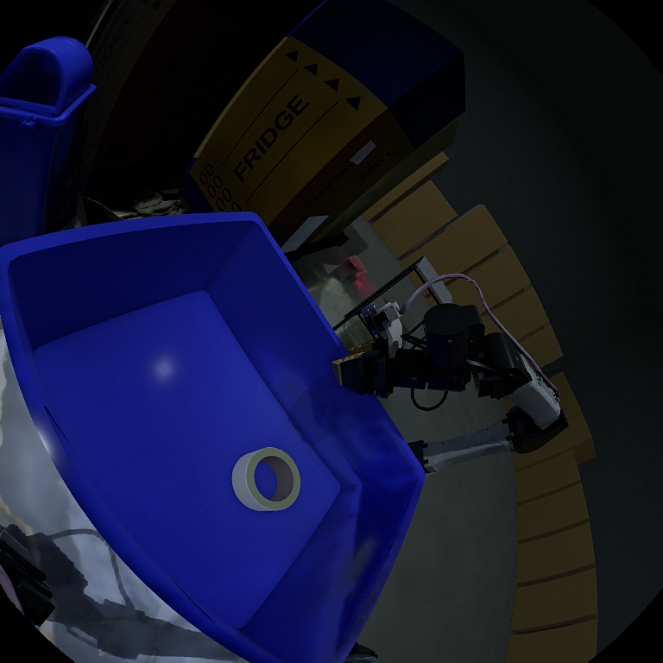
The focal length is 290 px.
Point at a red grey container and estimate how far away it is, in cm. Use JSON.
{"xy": [349, 266], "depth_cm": 226.4}
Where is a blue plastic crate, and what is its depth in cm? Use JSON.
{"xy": [201, 364], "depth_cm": 47.2}
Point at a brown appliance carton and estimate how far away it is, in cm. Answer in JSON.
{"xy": [283, 160], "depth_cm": 105.4}
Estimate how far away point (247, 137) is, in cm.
107.3
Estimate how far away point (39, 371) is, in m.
0.25
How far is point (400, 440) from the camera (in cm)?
44.6
